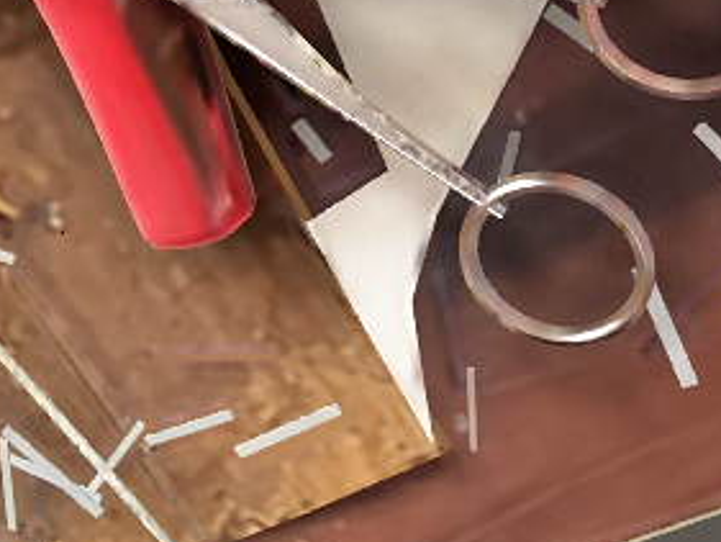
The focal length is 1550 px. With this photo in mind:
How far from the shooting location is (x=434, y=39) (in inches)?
8.49

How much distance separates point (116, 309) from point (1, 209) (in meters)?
0.02

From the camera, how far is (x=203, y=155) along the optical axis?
219mm

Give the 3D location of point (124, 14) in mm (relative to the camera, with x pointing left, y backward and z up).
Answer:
(31, -213, 34)

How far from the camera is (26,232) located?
0.829ft

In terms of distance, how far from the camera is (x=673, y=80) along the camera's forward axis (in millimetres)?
201

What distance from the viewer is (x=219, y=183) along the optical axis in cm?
22.1

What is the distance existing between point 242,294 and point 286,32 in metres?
0.05

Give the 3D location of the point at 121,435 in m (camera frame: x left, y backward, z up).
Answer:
(0.039, -0.264, -0.027)

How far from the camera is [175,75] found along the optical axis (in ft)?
0.71

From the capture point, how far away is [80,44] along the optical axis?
21.6 cm

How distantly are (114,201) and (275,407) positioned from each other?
0.04 m

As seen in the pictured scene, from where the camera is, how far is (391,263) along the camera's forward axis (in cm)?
23.2

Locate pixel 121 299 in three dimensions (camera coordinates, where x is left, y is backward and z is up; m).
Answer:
(0.037, -0.252, -0.004)

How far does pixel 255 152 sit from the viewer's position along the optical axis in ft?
0.76
